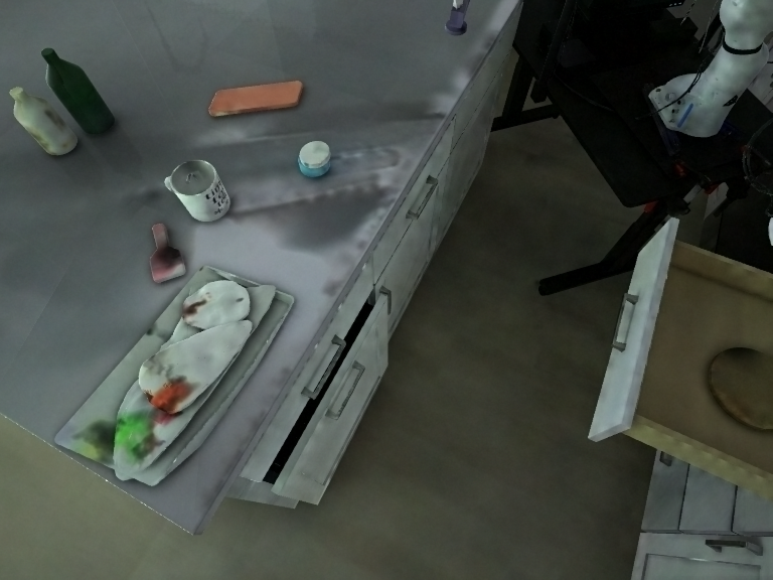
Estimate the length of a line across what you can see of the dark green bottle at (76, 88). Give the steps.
Real span ≈ 7.9 cm
Edges: (60, 101), (89, 79)
Span in the image = √((89 - 60)² + (101 - 79)²) = 36 px
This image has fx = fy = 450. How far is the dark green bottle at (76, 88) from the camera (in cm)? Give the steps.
Depth = focal length · real span / span in the image = 450 · 7.9 / 36 = 98.8 cm
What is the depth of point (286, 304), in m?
0.859
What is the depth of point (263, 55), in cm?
121.2
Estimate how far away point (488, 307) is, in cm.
189.6
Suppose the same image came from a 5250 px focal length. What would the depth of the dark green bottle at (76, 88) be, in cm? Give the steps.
Depth = focal length · real span / span in the image = 5250 · 7.9 / 36 = 1152.1 cm
